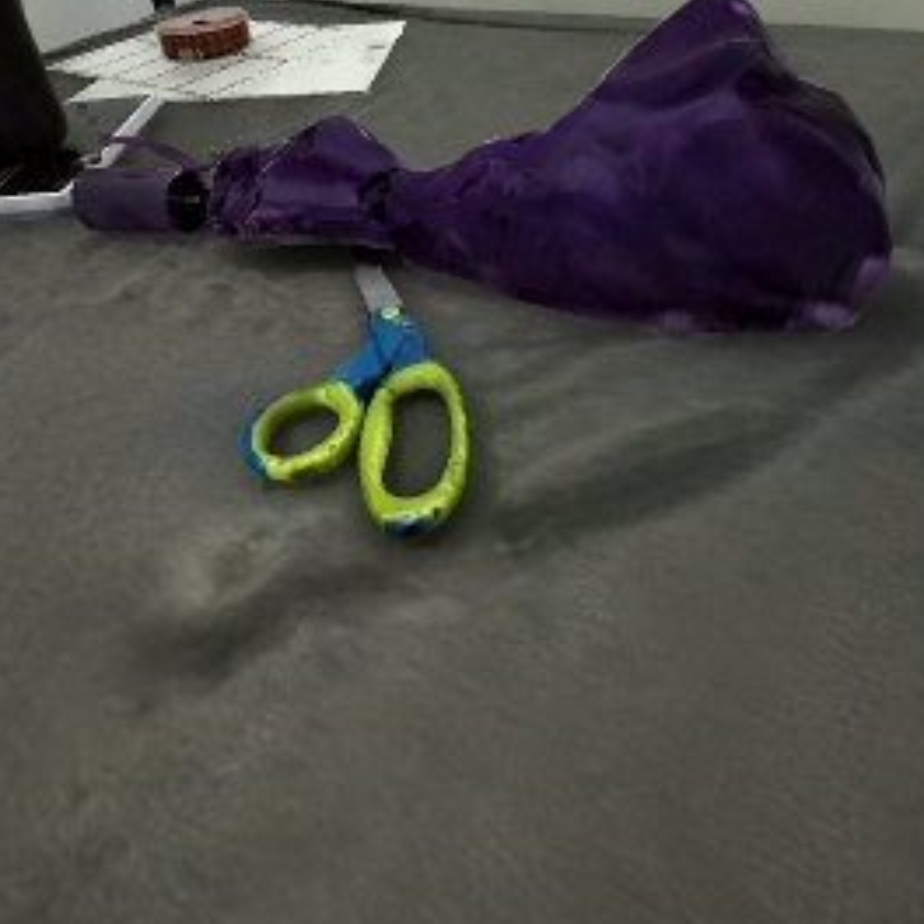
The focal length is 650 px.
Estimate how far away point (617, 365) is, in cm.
26.4
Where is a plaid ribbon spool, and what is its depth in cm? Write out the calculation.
Location: (190, 29)
Endpoints: (158, 45), (248, 27)
Apparent size = sqrt((248 - 158)**2 + (45 - 27)**2) = 92 px
True size ~ 9.2 cm
Distance = focal length * true size / apparent size = 650 * 9.2 / 92 = 65.0 cm
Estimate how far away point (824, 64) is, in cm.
49.9
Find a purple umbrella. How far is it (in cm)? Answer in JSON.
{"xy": [708, 99], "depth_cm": 25.4}
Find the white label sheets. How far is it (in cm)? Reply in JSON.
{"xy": [131, 68], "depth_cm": 66.6}
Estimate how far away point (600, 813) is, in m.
0.153
